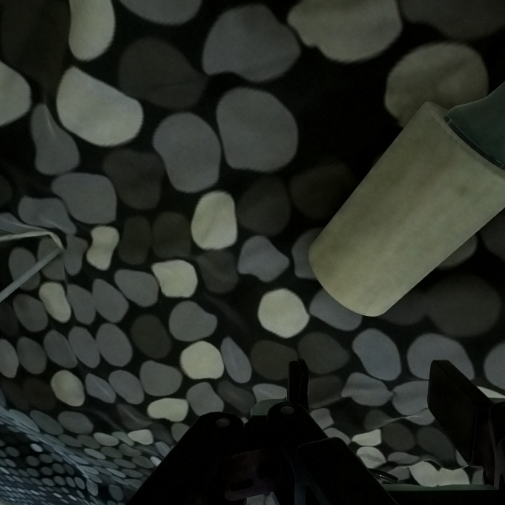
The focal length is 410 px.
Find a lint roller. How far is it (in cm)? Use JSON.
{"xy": [463, 156], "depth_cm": 17.0}
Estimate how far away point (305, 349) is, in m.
0.328
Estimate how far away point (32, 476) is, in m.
0.688
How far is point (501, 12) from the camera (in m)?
0.174
